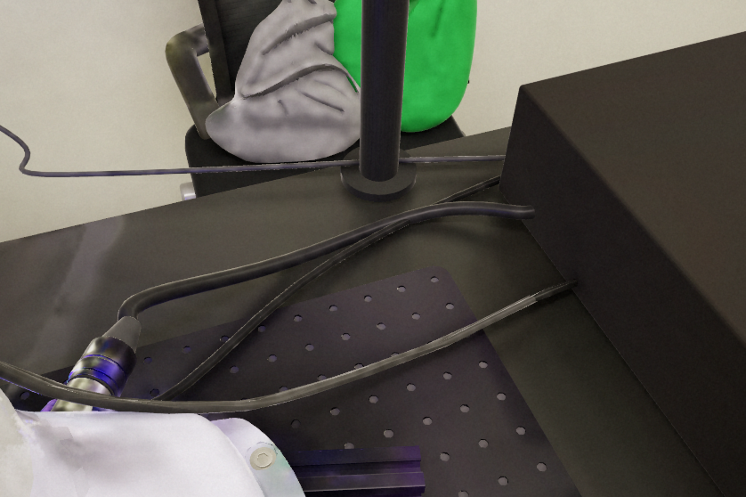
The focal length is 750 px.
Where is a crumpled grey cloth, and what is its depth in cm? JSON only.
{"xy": [285, 125], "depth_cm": 113.3}
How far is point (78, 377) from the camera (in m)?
0.374
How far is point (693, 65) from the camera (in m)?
0.550
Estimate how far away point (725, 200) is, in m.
0.458
